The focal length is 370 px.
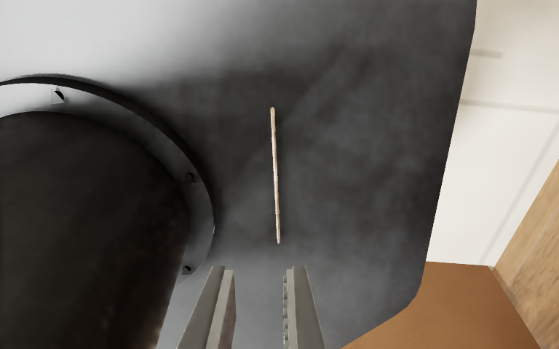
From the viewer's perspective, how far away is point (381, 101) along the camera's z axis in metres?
0.228

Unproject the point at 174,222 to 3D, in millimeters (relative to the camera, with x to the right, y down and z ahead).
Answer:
(-66, 30, 229)

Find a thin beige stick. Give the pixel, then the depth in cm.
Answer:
(276, 194), 26.1 cm

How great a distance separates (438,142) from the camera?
24.4 cm

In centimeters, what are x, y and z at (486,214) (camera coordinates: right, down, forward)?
(44.0, 8.4, 78.1)

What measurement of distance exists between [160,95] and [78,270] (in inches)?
4.58

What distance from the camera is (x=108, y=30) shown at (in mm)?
205

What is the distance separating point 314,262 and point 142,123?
0.569 feet

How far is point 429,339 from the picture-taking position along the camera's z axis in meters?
0.683

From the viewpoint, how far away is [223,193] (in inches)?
10.47

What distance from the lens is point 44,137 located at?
195 millimetres

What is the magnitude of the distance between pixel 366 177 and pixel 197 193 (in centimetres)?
11.8

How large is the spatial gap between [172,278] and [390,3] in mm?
200

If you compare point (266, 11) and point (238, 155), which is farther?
point (238, 155)

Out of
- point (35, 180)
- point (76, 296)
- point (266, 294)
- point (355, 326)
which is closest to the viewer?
point (76, 296)

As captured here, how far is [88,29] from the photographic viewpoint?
8.06 inches

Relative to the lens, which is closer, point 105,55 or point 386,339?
point 105,55

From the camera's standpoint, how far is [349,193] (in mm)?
266
